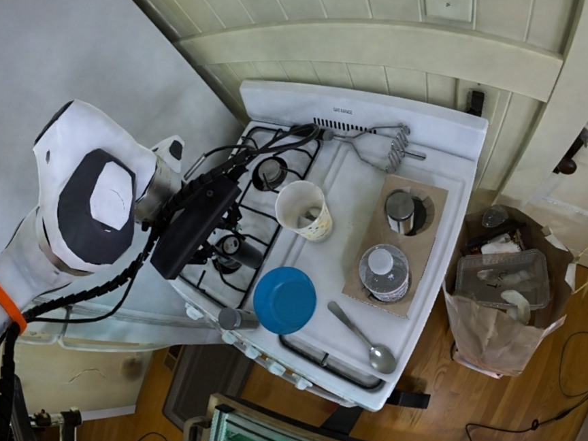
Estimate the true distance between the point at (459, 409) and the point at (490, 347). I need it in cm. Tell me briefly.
Around 89.6 cm.

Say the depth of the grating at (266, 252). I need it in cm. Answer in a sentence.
I'd say 64.3 cm.

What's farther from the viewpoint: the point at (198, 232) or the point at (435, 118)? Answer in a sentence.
That would be the point at (435, 118).

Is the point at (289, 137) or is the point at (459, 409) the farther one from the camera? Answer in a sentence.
The point at (459, 409) sits farther back.

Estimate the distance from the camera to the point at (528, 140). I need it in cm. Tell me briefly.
Maybe 45.2 cm.

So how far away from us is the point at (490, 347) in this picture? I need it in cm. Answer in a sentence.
I'd say 50.0 cm.

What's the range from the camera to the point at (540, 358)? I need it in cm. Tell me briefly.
Roughly 95.0 cm.

